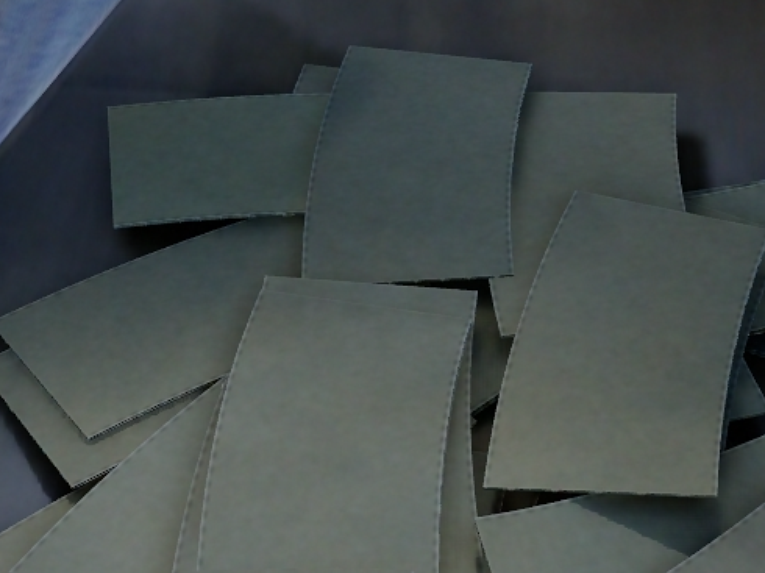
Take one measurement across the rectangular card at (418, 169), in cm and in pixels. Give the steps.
Actual size ~ 6.1 cm
Edge pixels: (314, 160), (511, 178)
Size in pixels = sqrt((511 - 314)**2 + (178 - 160)**2) = 198 px
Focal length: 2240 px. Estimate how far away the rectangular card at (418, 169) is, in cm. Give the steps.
Depth = focal length * actual size / size in pixels = 2240 * 6.1 / 198 = 69.0 cm
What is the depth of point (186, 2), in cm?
75.1
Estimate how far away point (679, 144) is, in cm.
71.7
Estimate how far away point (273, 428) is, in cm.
59.4
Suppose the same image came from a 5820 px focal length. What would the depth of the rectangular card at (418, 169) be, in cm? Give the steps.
Depth = focal length * actual size / size in pixels = 5820 * 6.1 / 198 = 179.3 cm
